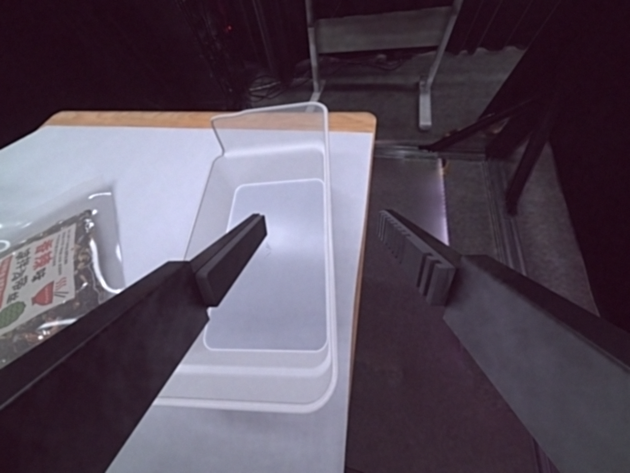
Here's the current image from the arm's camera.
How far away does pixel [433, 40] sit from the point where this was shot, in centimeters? Approx. 107.4 cm.
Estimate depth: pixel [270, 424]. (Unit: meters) Approx. 0.157 m.
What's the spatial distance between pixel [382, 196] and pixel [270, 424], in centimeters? Approx. 99.5 cm.
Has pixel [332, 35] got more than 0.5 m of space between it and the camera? Yes.
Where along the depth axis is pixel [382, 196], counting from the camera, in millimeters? Approx. 991 mm.
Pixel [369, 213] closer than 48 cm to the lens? No.
